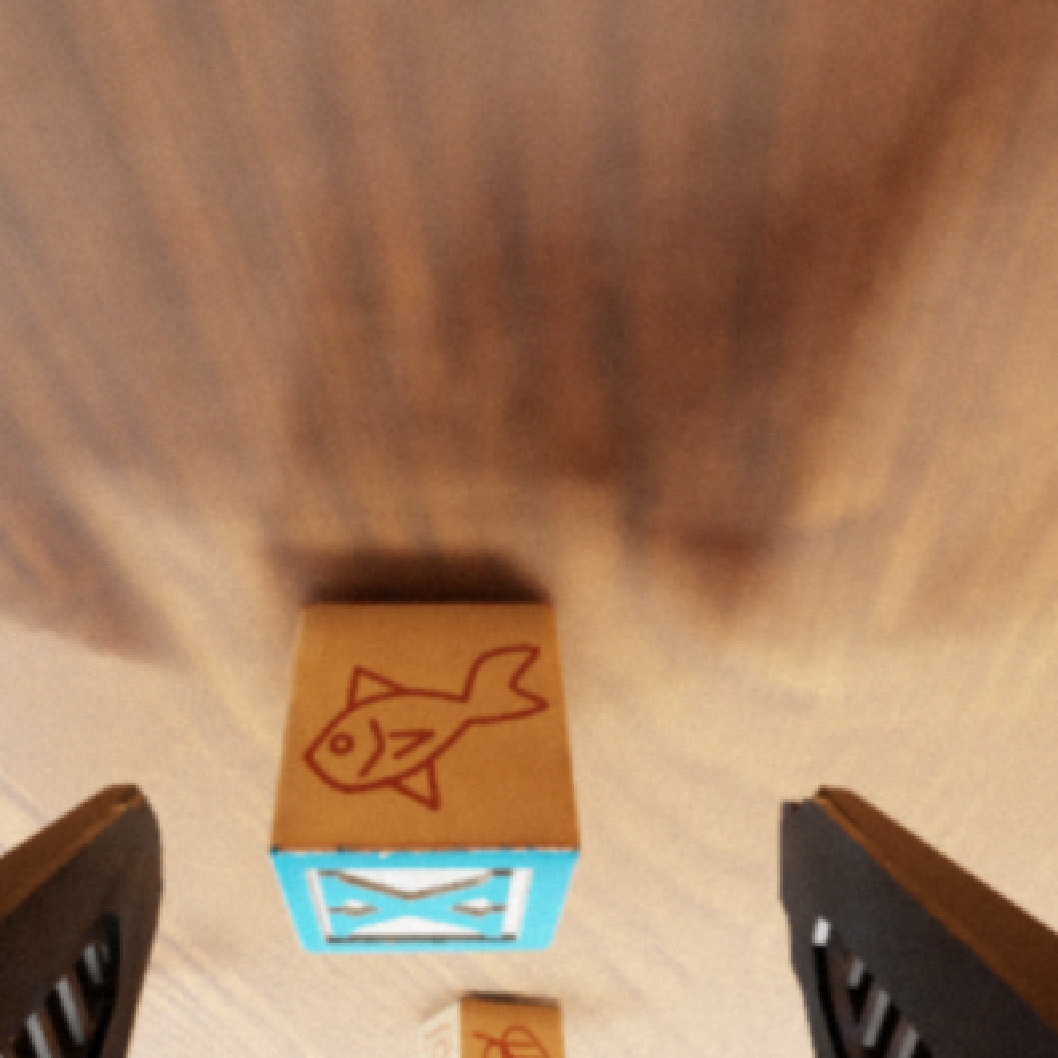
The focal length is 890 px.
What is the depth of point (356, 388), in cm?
8.0
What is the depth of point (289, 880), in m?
0.09
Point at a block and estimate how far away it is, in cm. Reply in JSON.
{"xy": [372, 781], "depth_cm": 8.8}
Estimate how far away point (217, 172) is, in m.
0.07
